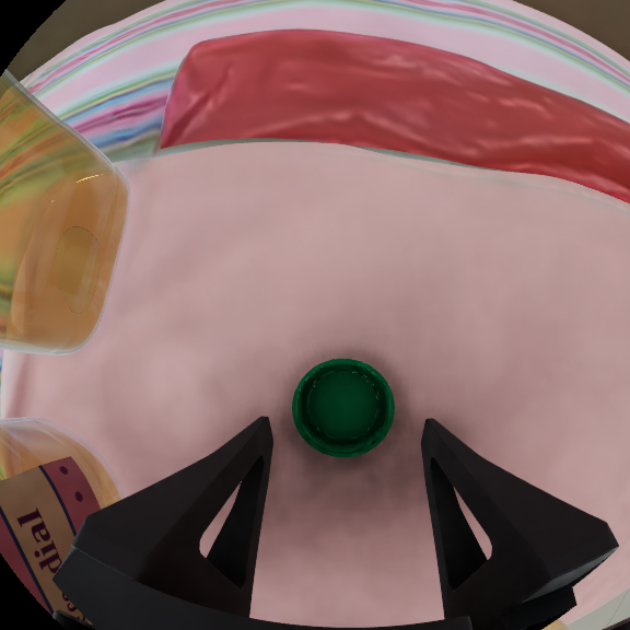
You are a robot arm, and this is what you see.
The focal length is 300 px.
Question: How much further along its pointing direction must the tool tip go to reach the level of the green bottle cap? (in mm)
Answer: 16 mm

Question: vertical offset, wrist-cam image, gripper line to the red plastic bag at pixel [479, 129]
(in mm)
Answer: up 126 mm

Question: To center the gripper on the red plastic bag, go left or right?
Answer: right

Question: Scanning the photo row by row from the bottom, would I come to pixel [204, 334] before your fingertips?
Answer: no

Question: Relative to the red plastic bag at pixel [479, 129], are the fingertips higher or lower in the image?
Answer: lower

